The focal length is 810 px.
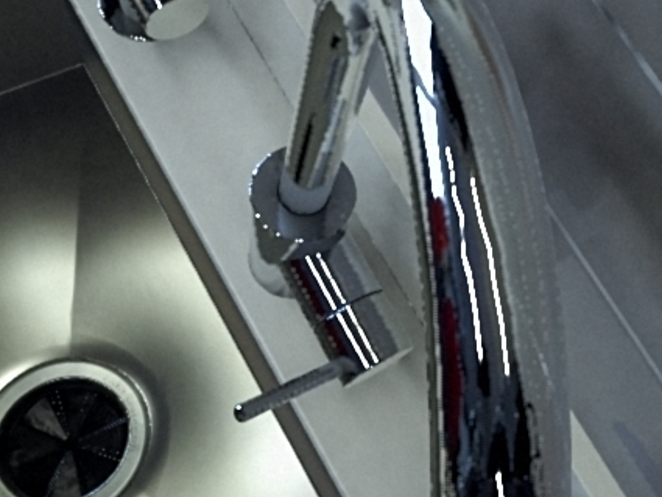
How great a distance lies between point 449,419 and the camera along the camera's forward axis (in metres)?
0.14

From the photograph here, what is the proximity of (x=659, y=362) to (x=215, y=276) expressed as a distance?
0.35 m

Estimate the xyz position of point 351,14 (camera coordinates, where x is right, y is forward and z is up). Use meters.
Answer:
(0.006, 0.230, 0.067)

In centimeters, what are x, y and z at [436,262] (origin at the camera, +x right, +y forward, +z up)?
(1.9, 14.0, -0.2)

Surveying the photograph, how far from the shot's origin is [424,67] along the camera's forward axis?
151mm

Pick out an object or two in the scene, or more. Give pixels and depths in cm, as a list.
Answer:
- tall faucet [444,53]: 15.0 cm

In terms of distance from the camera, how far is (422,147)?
0.478ft

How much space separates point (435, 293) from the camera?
14.0cm

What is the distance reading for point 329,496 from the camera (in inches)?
23.15

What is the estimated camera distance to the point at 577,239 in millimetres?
321

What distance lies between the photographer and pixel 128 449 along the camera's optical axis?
0.66 m

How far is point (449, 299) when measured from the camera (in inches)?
5.39
